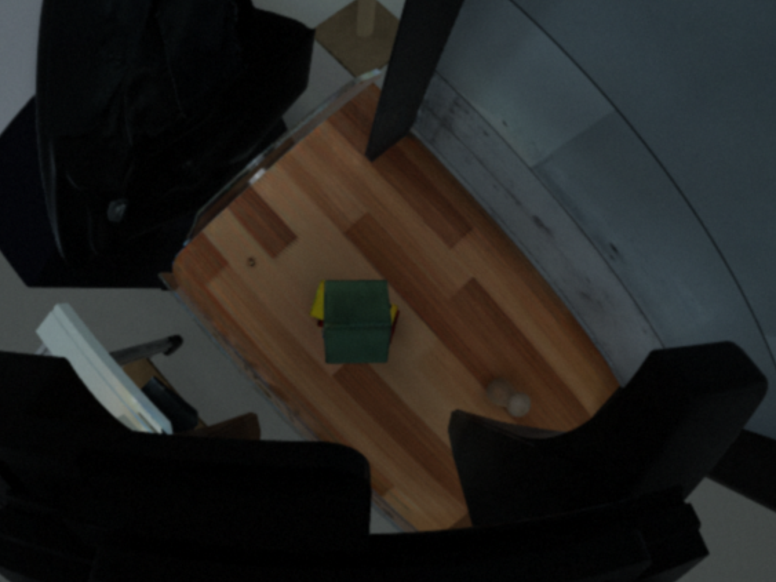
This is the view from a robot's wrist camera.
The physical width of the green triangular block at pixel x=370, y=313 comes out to 3 centimeters.
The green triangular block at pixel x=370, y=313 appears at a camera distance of 20 centimeters.
